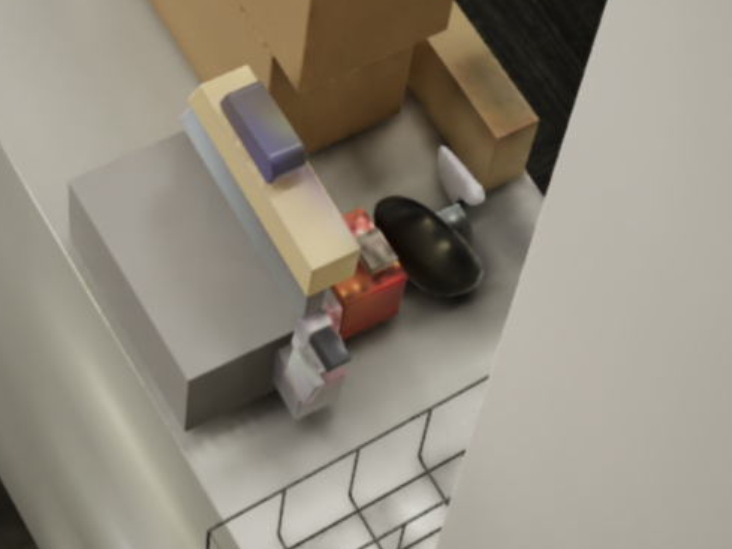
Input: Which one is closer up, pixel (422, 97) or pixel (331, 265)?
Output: pixel (331, 265)
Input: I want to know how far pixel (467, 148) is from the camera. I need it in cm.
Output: 253 cm
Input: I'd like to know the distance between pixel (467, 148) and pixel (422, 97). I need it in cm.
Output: 9 cm
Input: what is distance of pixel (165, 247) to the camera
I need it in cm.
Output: 235 cm
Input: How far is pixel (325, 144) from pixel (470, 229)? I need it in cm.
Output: 18 cm
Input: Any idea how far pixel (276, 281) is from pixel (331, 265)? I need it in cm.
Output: 17 cm
